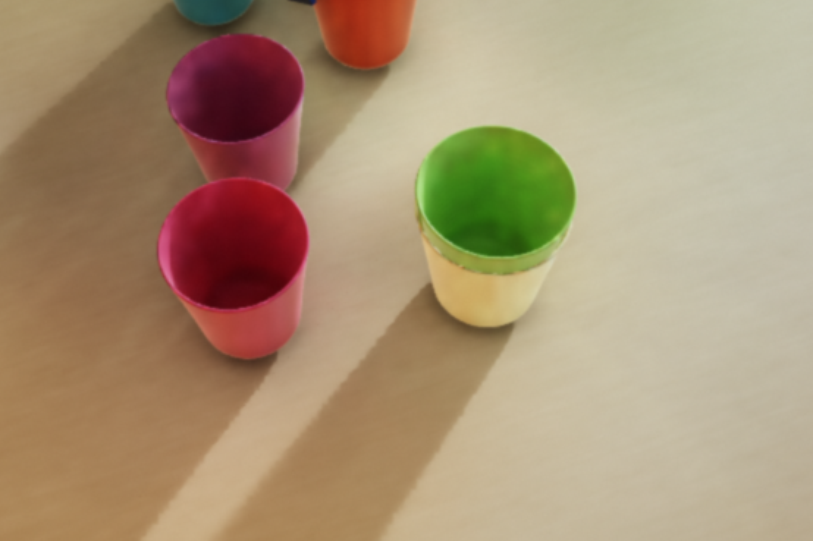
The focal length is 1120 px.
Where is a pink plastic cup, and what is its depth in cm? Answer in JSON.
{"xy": [241, 263], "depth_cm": 63.3}
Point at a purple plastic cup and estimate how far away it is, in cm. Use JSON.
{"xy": [248, 131], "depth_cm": 69.5}
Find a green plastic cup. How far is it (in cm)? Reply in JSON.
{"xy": [509, 191], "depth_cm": 59.3}
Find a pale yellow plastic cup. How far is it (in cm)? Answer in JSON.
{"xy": [493, 302], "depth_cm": 56.7}
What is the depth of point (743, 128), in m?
0.665
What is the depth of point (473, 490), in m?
0.561
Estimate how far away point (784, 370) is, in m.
0.578
